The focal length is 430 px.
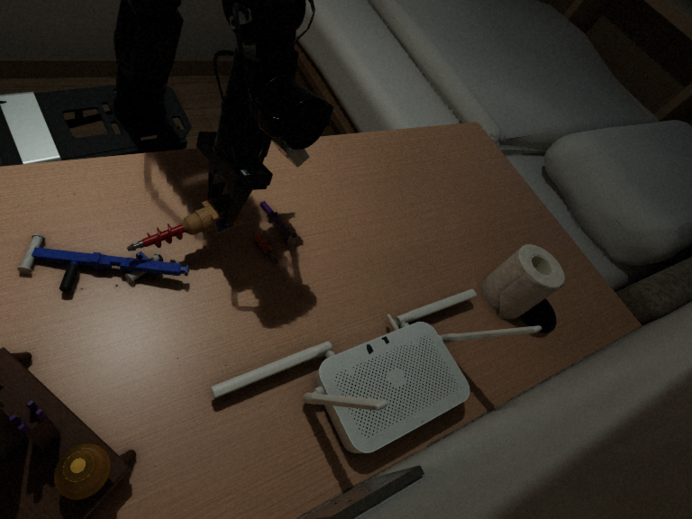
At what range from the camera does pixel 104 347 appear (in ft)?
1.56

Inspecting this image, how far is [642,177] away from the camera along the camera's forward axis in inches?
51.91

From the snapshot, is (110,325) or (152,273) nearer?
(110,325)

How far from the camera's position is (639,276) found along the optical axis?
1.40 m

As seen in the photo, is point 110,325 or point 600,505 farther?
point 110,325

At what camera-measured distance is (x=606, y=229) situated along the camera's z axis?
1.30 metres

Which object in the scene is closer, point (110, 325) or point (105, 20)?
point (110, 325)

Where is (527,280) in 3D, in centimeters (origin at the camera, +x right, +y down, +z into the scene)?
(27.1, 3.2, 68.1)

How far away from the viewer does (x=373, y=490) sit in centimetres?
33.6

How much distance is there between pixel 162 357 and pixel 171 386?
1.46 inches

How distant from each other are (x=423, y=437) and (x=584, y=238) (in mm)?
1026

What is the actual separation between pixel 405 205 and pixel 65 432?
2.050 feet

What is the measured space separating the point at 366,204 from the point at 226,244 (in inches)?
10.73

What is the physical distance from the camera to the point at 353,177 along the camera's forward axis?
0.80 metres

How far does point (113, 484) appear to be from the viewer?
0.38 meters

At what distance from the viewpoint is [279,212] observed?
0.69m

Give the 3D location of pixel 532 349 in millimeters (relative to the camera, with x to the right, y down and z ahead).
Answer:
(299, 146, 735)

